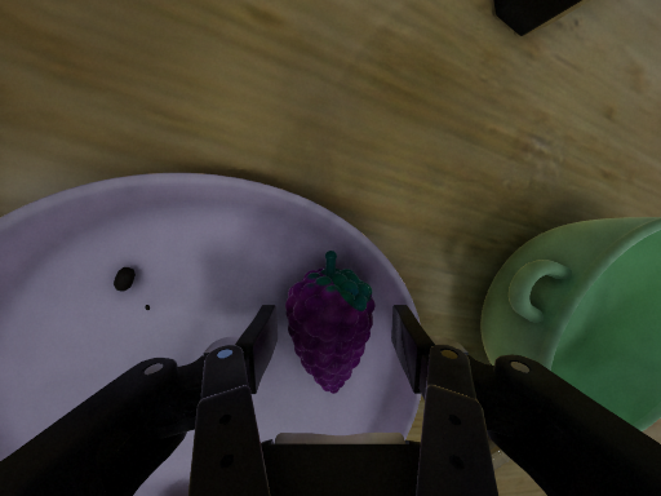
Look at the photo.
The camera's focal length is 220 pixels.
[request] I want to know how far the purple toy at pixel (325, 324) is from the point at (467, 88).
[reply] 159 mm
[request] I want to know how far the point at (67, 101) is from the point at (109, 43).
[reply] 31 mm
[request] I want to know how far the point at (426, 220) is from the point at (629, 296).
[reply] 196 mm
